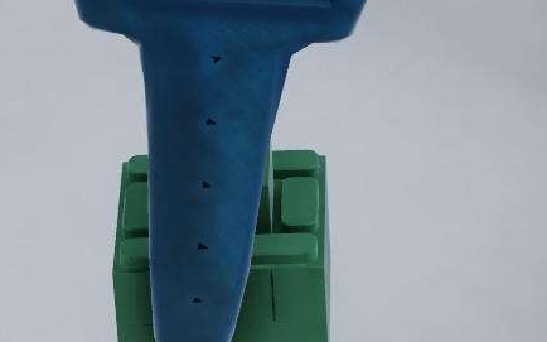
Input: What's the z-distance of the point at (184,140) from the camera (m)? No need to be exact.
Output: 0.61
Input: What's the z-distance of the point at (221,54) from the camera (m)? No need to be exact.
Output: 0.60
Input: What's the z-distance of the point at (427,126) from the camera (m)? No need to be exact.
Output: 0.79
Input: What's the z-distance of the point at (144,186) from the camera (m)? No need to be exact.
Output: 0.65
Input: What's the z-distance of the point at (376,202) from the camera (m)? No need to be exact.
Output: 0.77
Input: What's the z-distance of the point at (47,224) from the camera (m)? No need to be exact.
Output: 0.76
